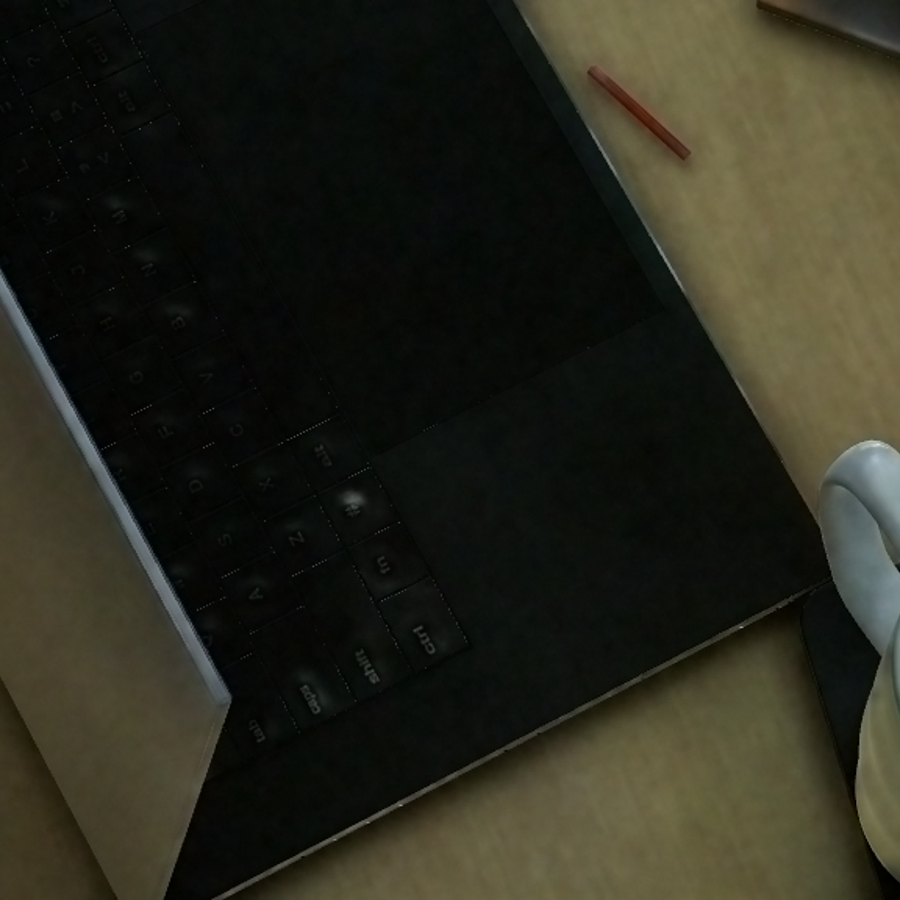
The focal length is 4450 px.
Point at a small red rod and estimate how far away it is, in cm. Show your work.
Location: (680, 152)
Edge pixels: (589, 67), (688, 157)
Size in the image = √((688 − 589)² + (157 − 67)²) = 134 px
Physical size ≈ 4.2 cm
Distance from the camera = focal length × physical size ÷ size in the image = 4450 × 4.2 ÷ 134 = 139.5 cm
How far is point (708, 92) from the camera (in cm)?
136.9
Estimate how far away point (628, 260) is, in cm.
133.6
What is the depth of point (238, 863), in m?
1.275
